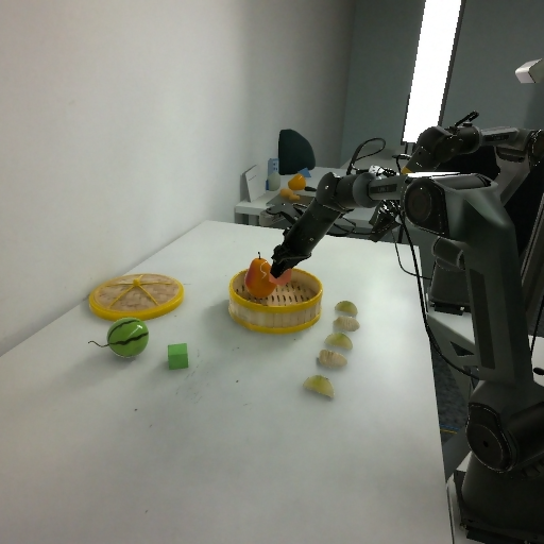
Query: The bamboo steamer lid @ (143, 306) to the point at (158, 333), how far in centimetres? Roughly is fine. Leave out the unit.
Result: 9
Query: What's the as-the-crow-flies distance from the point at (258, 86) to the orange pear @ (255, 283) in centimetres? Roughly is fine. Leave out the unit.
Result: 137
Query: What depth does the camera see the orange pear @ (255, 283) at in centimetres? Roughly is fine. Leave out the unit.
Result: 94
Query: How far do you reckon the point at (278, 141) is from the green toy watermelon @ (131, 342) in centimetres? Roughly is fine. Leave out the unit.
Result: 193
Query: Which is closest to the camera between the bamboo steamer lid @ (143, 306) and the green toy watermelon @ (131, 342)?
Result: green toy watermelon
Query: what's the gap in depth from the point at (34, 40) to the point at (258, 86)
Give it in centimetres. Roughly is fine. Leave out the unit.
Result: 121
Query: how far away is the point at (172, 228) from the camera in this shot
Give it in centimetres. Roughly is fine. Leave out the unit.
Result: 135
